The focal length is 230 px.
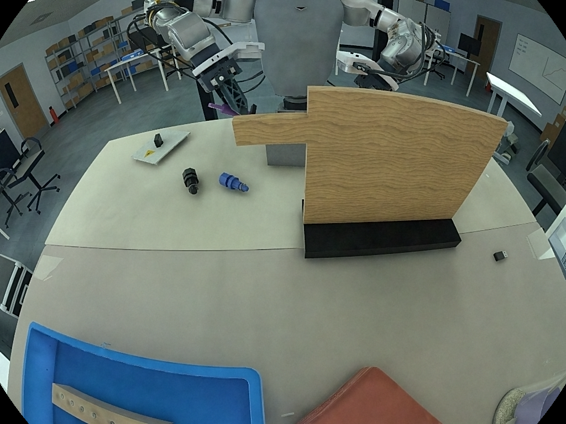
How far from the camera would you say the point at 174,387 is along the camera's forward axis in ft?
0.62

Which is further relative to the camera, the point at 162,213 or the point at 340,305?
the point at 162,213

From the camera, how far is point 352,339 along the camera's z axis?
22.9 centimetres

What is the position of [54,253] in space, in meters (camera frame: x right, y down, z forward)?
(-0.489, 0.088, 0.309)

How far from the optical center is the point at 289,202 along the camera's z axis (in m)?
0.36

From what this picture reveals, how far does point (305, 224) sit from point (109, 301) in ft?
1.05

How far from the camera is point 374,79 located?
30.7cm

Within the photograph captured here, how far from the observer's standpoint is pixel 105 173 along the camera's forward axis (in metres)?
0.46

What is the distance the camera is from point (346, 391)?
6.40 inches

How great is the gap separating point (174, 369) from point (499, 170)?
0.79m

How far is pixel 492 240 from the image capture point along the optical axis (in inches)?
11.46

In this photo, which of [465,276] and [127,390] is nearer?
[127,390]

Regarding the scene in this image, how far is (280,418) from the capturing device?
173 millimetres

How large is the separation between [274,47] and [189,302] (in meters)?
0.54

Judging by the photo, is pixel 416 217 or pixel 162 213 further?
pixel 162 213

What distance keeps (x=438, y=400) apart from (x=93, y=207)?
686 millimetres

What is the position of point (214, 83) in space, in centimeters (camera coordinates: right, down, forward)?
(-10.1, -18.8, 28.7)
